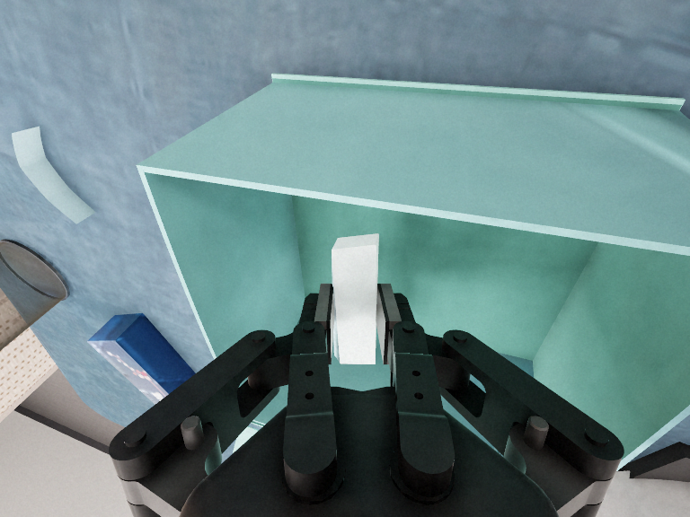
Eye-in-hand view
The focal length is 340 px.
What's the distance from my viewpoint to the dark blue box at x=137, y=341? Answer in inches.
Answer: around 13.8 inches
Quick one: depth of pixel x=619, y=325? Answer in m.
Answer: around 0.132 meters
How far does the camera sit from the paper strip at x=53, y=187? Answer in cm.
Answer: around 25.6 centimeters
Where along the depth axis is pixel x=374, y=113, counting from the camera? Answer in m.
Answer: around 0.129 meters
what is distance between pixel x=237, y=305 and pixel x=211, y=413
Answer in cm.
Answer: around 7.0 centimeters
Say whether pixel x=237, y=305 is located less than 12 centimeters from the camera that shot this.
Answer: no
